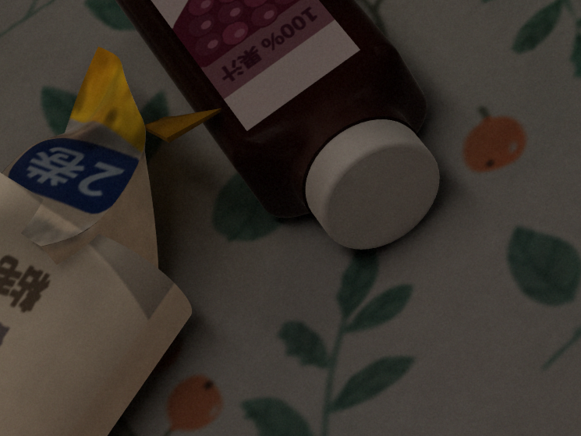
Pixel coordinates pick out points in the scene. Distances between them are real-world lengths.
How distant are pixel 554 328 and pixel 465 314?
1.17 inches

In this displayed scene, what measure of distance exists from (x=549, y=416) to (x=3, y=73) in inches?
11.16

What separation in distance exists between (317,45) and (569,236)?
101 mm

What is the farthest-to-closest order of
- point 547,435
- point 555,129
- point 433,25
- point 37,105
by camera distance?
point 37,105
point 433,25
point 555,129
point 547,435

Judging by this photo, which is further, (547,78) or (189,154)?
(189,154)

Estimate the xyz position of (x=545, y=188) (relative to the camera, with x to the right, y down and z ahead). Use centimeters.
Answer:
(7.7, -0.9, 71.4)

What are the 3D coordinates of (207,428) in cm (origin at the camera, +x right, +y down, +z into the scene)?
(-2.5, 6.4, 71.4)

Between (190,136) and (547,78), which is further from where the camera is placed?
(190,136)

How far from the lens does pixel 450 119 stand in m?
0.748

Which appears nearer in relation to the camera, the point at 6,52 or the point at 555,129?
the point at 555,129

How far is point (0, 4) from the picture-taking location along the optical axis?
0.881m

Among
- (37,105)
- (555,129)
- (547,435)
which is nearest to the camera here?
(547,435)

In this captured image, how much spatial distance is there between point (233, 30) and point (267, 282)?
0.083 metres

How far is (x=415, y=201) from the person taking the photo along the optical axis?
0.719m

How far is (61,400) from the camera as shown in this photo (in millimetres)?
697

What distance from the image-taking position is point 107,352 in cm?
70.4

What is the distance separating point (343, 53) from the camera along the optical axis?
2.384 feet

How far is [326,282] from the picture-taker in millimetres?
729

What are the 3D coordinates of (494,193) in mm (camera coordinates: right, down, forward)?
(62, -8, 721)

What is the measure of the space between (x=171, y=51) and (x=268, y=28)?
36mm

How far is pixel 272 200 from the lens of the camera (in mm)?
737

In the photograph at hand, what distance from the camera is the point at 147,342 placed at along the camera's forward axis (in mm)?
713

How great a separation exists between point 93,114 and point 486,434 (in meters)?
0.185
